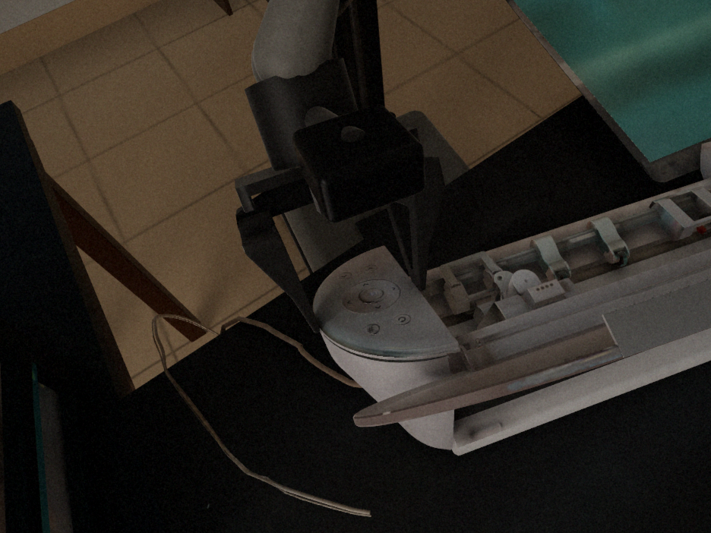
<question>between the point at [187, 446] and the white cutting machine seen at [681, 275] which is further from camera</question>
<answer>the point at [187, 446]</answer>
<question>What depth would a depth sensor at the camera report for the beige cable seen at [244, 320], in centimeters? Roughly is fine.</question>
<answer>41 centimetres</answer>
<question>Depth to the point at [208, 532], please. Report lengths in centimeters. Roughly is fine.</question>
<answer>34 centimetres</answer>
